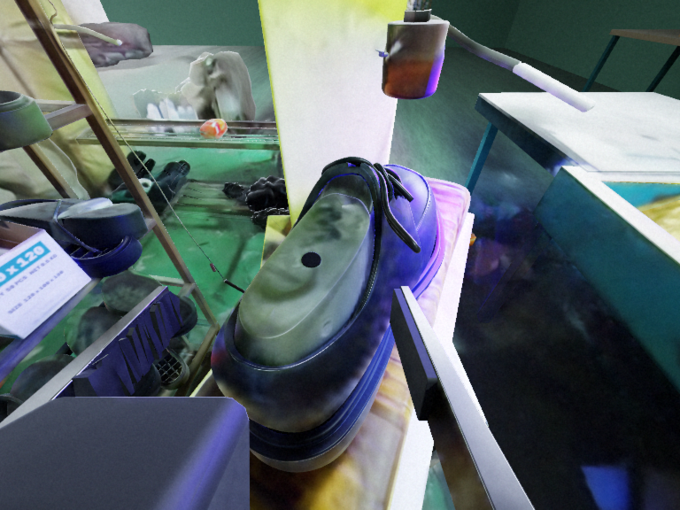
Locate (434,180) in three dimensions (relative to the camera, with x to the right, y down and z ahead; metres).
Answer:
(0.118, -0.096, 0.349)

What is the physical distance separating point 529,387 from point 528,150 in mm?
847

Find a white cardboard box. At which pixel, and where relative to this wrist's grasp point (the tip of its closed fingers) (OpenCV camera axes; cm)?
(19,300), offset (-39.2, 3.6, 21.3)

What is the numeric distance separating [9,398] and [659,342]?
1.156 m

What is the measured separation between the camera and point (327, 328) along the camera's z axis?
0.399ft

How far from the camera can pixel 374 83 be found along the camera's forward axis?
36.7 cm

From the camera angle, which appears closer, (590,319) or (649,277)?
(649,277)

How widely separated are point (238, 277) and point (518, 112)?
55.05 inches

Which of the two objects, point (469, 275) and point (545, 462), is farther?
point (469, 275)

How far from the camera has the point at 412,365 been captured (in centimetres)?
9.1

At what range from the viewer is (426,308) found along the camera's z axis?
237mm

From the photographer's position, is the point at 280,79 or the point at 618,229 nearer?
the point at 280,79

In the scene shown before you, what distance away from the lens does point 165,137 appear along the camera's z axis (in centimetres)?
140.6

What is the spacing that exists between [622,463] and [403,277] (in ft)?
3.995

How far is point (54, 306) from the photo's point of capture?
375 mm

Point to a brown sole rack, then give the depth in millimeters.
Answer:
(114, 152), 442 millimeters

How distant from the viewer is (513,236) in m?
1.613

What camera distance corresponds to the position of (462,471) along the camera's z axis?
63mm

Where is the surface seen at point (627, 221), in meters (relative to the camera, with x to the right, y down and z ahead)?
(0.587, -0.068, 0.575)
